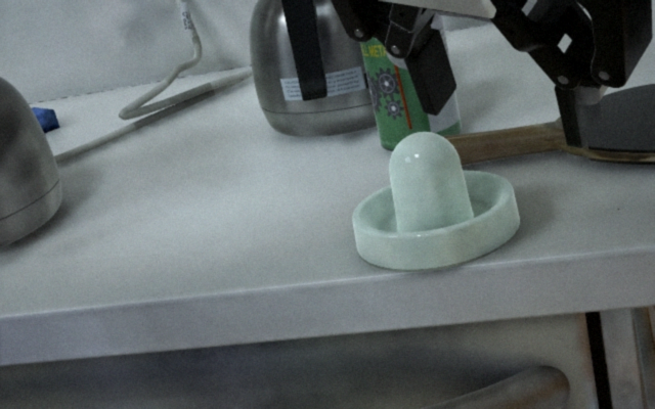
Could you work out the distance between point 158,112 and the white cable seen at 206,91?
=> About 0.066 m.
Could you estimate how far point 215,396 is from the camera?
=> About 0.643 m.
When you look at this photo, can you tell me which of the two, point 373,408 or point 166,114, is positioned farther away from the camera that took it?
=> Point 166,114.
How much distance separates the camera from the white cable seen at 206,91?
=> About 1.075 m.
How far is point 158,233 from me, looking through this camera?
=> About 0.719 m.
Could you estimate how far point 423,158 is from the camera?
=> About 0.572 m.
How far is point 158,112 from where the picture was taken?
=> About 1.037 m.
